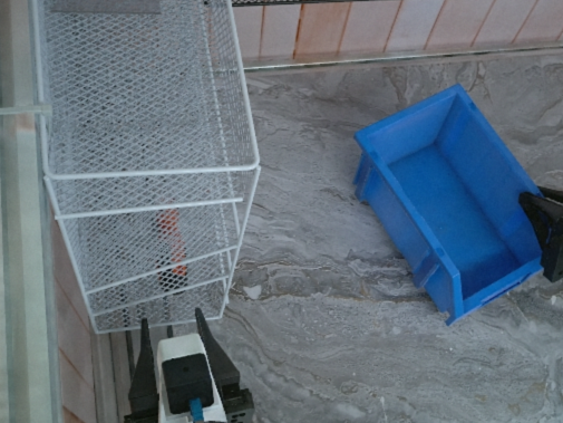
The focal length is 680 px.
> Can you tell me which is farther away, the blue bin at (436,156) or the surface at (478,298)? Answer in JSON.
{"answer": "blue bin at (436,156)"}
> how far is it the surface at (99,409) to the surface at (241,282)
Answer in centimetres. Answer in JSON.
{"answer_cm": 21.6}
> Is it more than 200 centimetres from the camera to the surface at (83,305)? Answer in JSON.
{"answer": false}
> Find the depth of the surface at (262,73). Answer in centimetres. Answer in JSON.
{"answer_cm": 94.0}
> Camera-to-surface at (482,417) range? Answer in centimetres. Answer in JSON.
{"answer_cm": 77.3}
